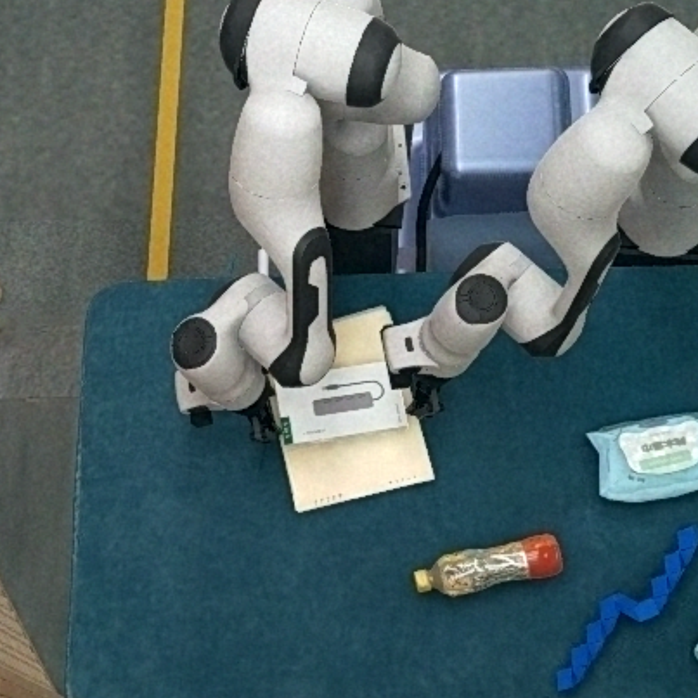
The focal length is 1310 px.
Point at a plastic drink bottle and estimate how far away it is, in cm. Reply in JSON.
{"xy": [522, 556], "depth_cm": 188.7}
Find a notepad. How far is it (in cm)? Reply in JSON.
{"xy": [371, 473], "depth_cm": 200.4}
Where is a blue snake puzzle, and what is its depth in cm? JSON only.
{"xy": [627, 608], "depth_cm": 187.8}
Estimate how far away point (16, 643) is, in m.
2.522
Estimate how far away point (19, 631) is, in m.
2.636
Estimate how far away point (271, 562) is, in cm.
197.9
